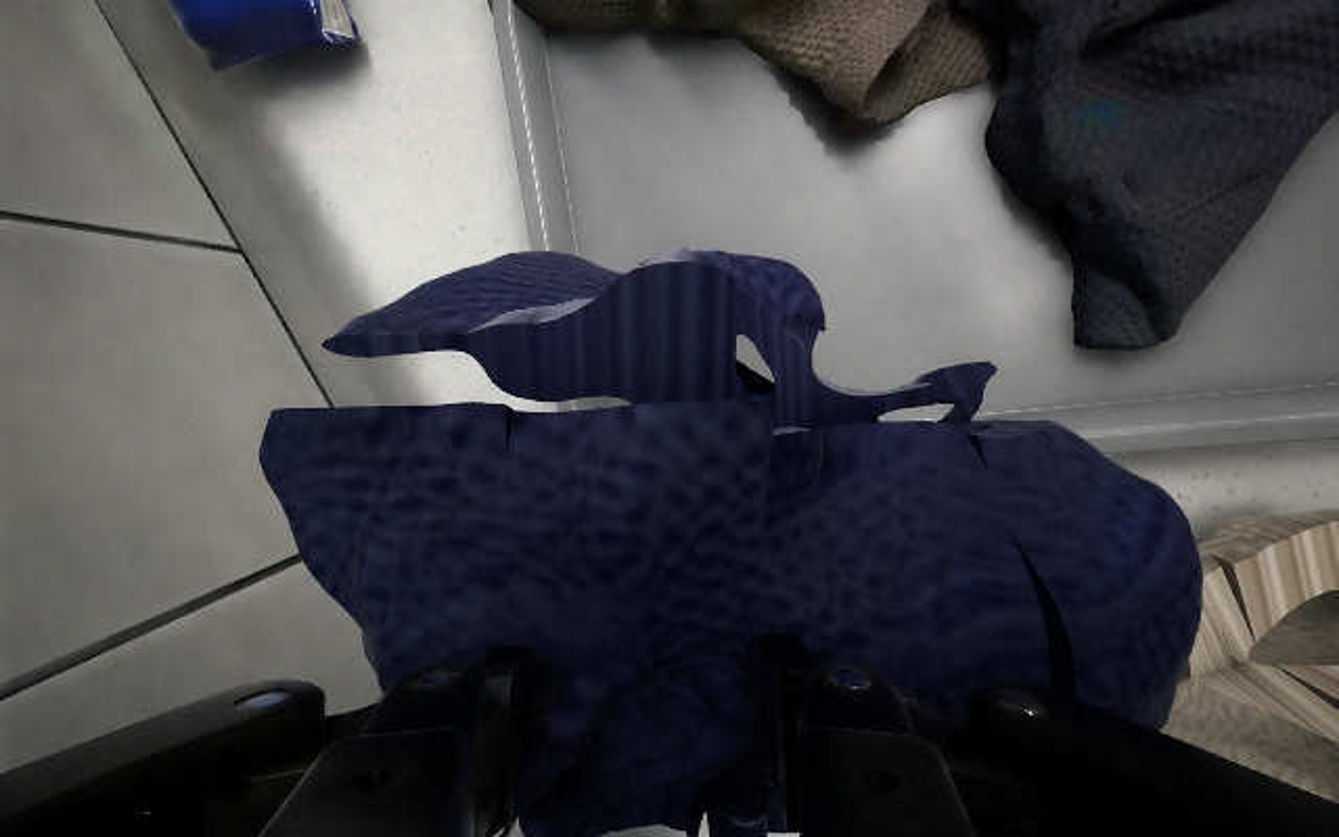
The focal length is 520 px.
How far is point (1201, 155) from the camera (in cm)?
20.2
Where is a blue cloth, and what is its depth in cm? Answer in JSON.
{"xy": [634, 557], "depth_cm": 8.5}
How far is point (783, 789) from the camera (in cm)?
7.6
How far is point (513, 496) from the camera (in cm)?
9.4
